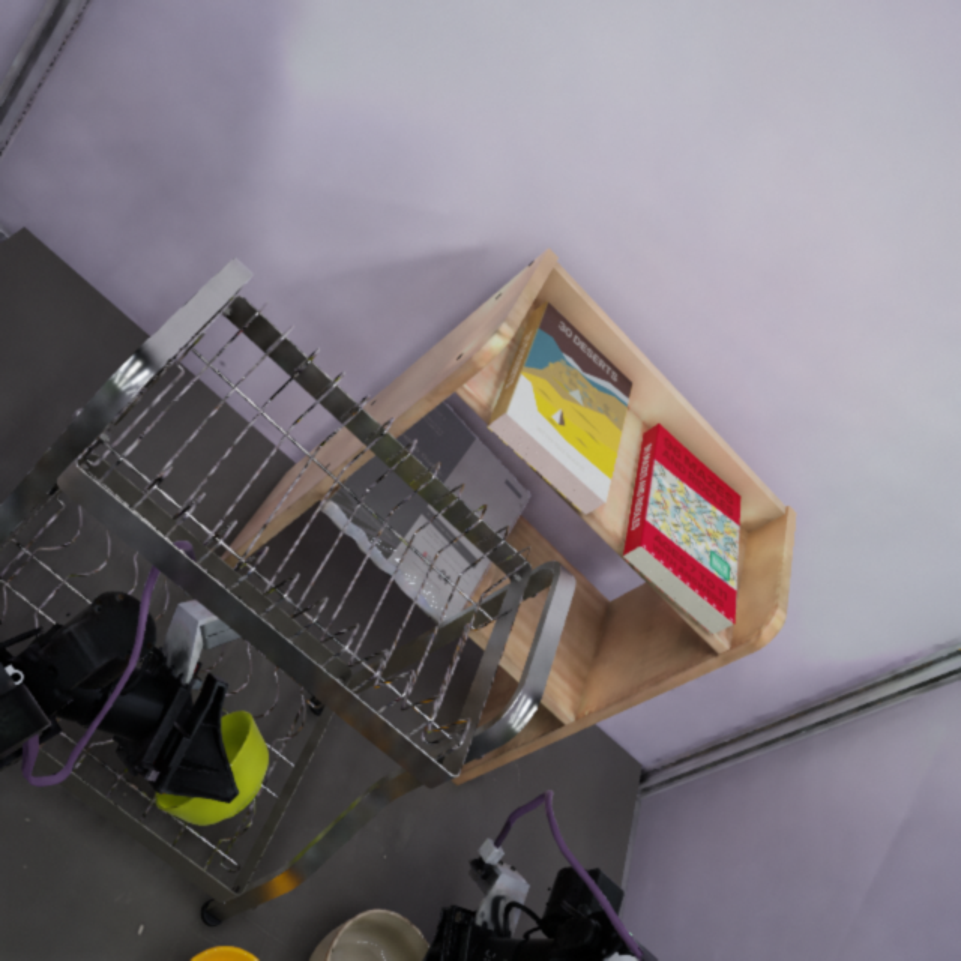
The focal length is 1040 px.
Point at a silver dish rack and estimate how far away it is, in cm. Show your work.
Location: (83, 439)
Edges: (61, 435), (429, 788)
Size in pixels = sqrt((429 - 61)**2 + (788 - 435)**2) = 510 px
Real size ~ 37.7 cm
Distance = focal length * real size / size in pixels = 1040 * 37.7 / 510 = 76.9 cm
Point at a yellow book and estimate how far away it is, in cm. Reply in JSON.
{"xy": [577, 395], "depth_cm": 100.5}
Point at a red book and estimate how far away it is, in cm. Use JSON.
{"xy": [673, 550], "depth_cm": 99.0}
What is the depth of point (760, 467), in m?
1.20
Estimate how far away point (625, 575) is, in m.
1.35
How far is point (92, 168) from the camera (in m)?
1.17
